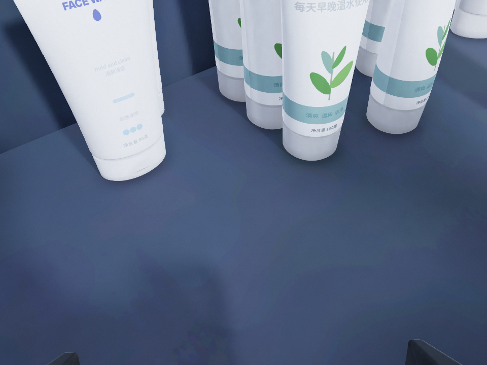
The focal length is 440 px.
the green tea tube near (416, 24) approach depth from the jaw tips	16.7 cm
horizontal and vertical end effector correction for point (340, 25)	right: 5.0 cm and up: 7.3 cm
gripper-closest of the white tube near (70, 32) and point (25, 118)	the white tube near (70, 32)
